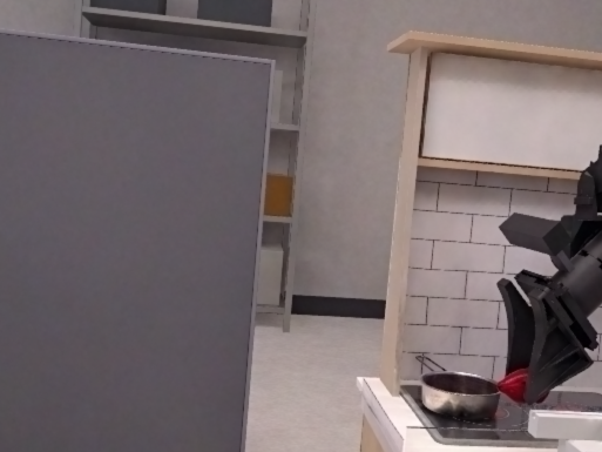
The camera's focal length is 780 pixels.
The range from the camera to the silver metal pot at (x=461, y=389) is 0.95 m.
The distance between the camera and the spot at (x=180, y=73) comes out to 1.63 m.
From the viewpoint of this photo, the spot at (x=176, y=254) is 1.66 m away.
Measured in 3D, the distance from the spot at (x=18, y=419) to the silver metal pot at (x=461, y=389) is 1.06 m.
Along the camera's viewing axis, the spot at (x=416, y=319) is 1.02 m out.
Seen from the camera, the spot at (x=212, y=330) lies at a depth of 1.69 m.
